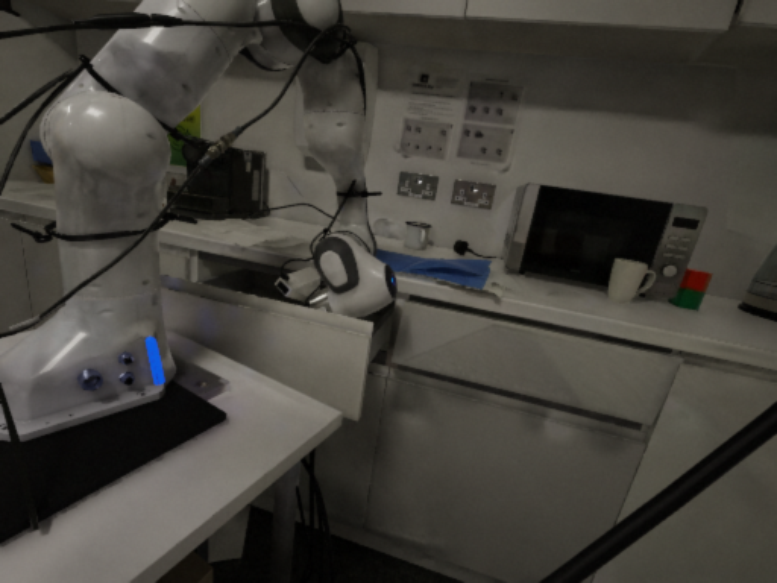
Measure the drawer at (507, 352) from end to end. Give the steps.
Actual size: about 59.1 cm
Edge pixels: (399, 326), (667, 391)
Size in pixels = sqrt((667 - 399)^2 + (391 - 326)^2) = 276 px
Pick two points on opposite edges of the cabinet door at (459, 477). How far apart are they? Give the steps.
Actual size: about 59.7 cm
Edge pixels: (375, 456), (616, 517)
Size in pixels = sqrt((616 - 375)^2 + (517 - 456)^2) = 249 px
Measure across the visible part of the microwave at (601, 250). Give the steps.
Actual size: about 23.8 cm
Edge pixels: (597, 285), (610, 194)
Size in pixels = sqrt((610 - 597)^2 + (285 - 194)^2) = 92 px
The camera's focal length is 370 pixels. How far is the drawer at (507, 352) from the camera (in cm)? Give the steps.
Distance = focal length * actual size / size in pixels = 370 * 59.1 / 276 = 79.2 cm
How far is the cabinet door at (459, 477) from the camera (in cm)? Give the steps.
Distance = focal length * actual size / size in pixels = 370 * 59.7 / 249 = 88.7 cm
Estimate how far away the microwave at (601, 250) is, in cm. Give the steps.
Distance = focal length * actual size / size in pixels = 370 * 23.8 / 92 = 95.7 cm
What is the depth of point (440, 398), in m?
0.906
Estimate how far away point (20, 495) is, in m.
0.352
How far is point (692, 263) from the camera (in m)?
1.195
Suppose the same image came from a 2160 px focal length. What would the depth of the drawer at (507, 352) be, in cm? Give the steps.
Distance = focal length * actual size / size in pixels = 2160 * 59.1 / 276 = 462.5 cm
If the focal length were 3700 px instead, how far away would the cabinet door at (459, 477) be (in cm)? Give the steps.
Distance = focal length * actual size / size in pixels = 3700 * 59.7 / 249 = 887.1 cm
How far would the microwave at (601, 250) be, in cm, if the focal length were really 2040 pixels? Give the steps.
Distance = focal length * actual size / size in pixels = 2040 * 23.8 / 92 = 527.7 cm
